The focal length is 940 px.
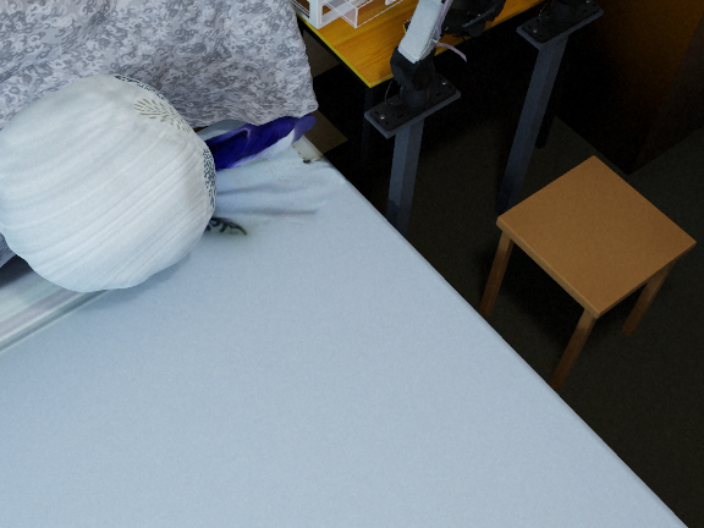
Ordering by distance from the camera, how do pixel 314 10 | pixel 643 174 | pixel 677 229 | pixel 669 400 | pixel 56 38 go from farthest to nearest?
1. pixel 643 174
2. pixel 669 400
3. pixel 677 229
4. pixel 314 10
5. pixel 56 38

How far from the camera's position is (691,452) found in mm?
2439

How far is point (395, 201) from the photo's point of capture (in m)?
2.320

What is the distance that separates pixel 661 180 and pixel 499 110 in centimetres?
55.6

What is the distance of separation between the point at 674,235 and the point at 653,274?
132mm

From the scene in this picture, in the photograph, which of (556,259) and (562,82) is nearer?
(556,259)

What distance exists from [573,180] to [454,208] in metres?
0.550

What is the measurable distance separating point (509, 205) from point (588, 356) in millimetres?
505

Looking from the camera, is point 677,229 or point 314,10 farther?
point 677,229

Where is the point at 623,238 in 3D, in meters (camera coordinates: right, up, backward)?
(0.649, 0.060, -2.264)

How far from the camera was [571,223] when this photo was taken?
2284mm

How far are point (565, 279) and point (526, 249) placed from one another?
0.398 ft

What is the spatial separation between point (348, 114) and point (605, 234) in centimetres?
72.4

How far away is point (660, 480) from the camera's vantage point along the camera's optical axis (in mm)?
2391

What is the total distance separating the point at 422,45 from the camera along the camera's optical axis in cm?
188.6

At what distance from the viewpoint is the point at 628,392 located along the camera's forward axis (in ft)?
8.291

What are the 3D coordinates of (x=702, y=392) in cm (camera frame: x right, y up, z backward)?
(93.5, -34.4, -253.8)

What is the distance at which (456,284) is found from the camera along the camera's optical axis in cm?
269.7

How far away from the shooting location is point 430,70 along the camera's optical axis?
6.576ft

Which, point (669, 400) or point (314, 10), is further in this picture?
point (669, 400)

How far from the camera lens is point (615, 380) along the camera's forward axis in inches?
100.23

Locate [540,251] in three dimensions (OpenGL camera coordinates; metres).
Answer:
(0.446, 0.030, -2.233)

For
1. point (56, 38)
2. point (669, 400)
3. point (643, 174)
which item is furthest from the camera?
point (643, 174)
